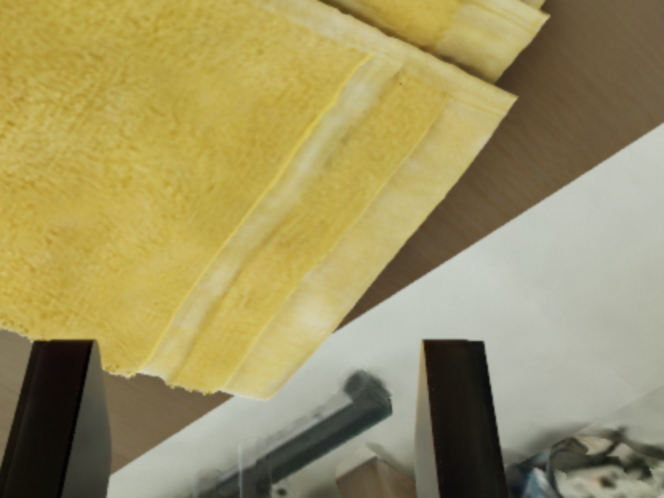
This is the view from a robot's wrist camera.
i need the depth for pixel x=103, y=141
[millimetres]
About 321 mm

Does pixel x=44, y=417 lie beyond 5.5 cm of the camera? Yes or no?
Yes

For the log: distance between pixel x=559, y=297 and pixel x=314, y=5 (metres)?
About 1.208 m

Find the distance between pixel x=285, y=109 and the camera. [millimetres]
About 318 mm

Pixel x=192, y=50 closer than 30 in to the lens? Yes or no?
Yes

